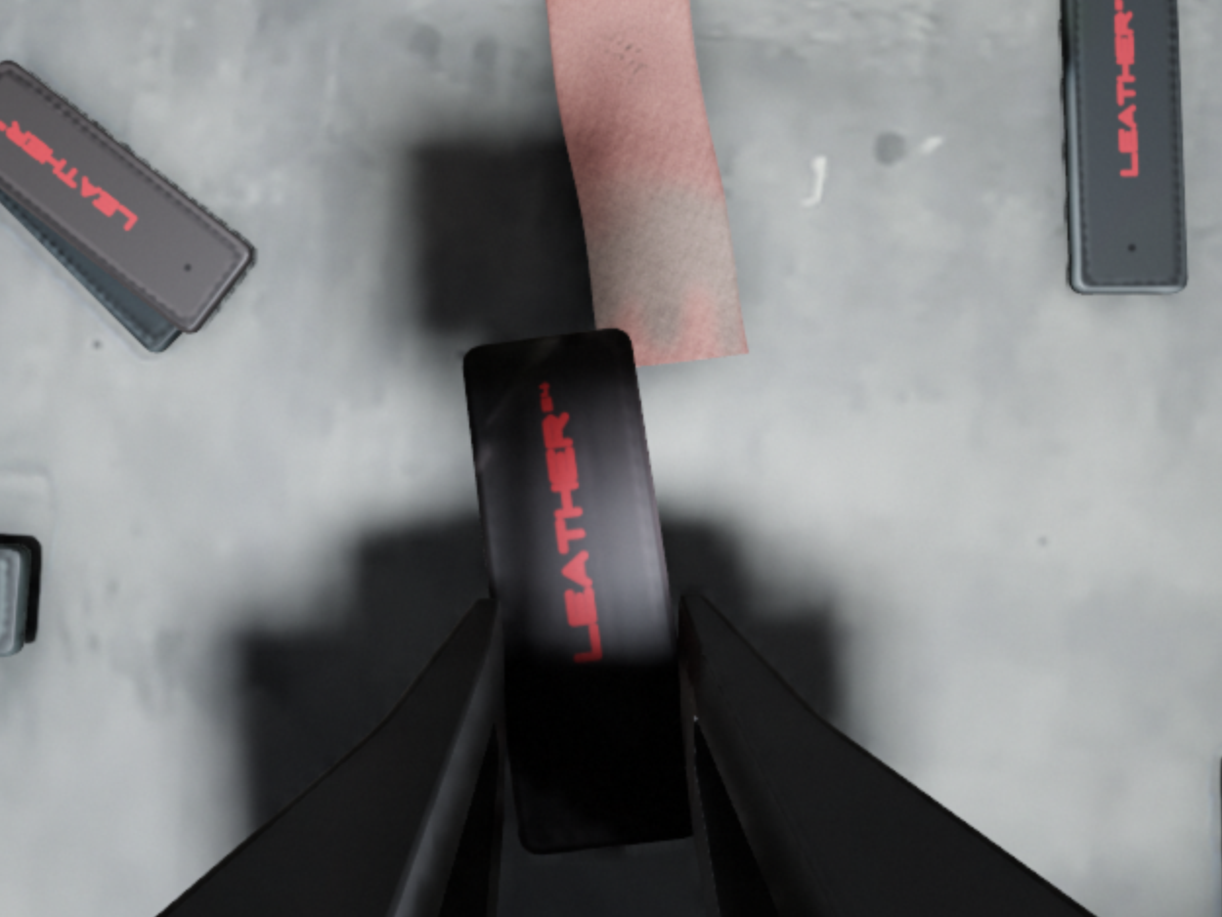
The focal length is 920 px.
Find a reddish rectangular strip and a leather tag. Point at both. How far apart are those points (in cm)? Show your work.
Reddish rectangular strip: at (648, 118), depth ≈ 17.8 cm
Leather tag: at (560, 661), depth ≈ 11.5 cm
Gap in the image plane ≈ 8.9 cm
Depth gap = 17.8 - 11.5 = 6.3 cm
Distance = sqrt(gap in the image plane^2 + depth gap^2) = sqrt(8.9^2 + 6.3^2) = 10.9 cm
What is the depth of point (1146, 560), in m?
0.18
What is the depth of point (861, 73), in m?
0.18
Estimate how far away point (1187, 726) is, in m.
0.17
